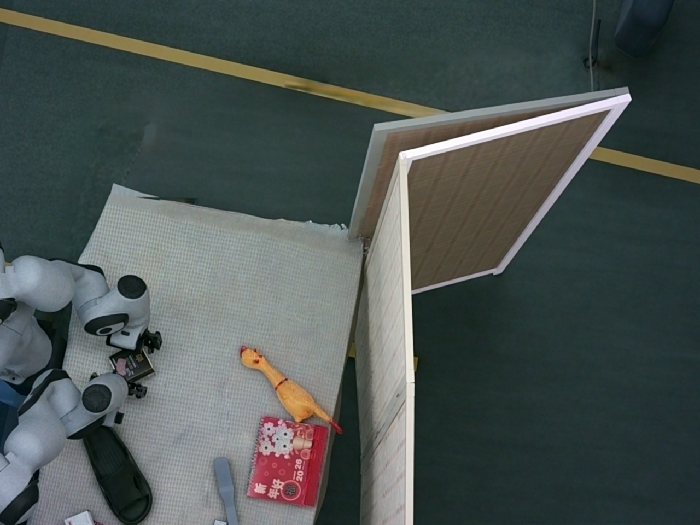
Give me the range from the camera to the folding screen at x=415, y=175.

10.9 ft.

I'm checking: the black slipper at x=121, y=477 further than 20 ft from the camera?

No.

Are the camera and the yellow rubber chicken at x=287, y=396 separated by more than 9 ft?

Yes.

If I'm looking through this camera, how far away is the grey brush at x=225, y=493?

12.9 ft.

Estimate depth: the red calendar at x=282, y=456.

13.0 ft.

How far do you reckon the black slipper at x=121, y=477 is from the yellow rubber chicken at x=287, y=396?

1.6 ft.

In this picture, how far from the camera is pixel x=133, y=406?

13.1 ft.

How much distance lies between the red calendar at x=282, y=456 and pixel x=108, y=252, point to point?

2.4 ft.

